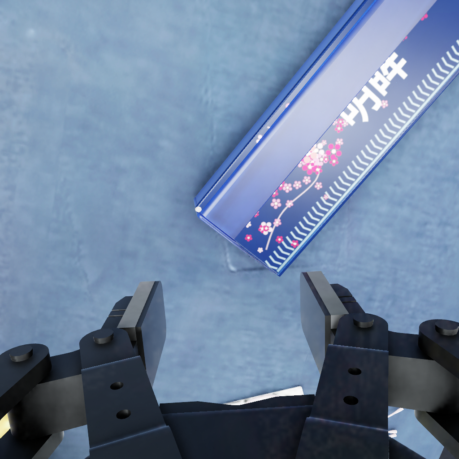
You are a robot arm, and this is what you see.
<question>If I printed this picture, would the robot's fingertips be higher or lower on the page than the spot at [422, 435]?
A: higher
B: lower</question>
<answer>A: higher</answer>
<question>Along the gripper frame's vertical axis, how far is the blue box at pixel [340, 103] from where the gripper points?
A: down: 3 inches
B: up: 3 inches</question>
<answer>B: up: 3 inches</answer>
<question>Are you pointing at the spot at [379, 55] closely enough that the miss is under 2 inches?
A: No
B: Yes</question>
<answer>A: No</answer>
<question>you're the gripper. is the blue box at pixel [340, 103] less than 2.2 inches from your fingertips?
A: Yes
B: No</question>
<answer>B: No</answer>
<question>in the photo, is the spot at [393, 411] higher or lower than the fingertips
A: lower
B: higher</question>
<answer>A: lower</answer>
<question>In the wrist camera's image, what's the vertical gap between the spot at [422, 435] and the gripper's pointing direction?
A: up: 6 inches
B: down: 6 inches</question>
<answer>B: down: 6 inches</answer>
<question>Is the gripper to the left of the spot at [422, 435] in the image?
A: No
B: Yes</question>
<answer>B: Yes</answer>
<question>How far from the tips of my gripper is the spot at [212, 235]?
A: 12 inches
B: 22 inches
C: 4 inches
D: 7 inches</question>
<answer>C: 4 inches</answer>
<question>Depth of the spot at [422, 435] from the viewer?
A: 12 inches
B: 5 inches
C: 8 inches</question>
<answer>A: 12 inches</answer>
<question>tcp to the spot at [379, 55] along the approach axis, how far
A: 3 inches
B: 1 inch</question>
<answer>A: 3 inches</answer>
